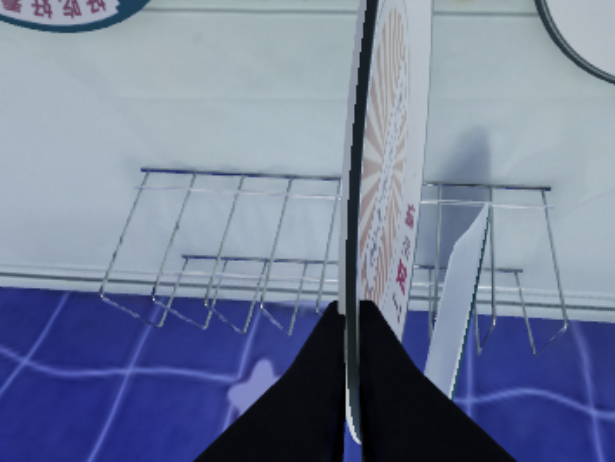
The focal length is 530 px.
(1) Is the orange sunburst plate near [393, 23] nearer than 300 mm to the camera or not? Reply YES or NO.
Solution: YES
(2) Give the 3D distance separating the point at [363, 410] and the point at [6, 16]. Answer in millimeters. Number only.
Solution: 310
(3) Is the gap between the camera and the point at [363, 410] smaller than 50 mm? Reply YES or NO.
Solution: NO
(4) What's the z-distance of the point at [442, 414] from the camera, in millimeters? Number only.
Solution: 65
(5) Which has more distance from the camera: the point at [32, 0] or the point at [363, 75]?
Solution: point at [32, 0]
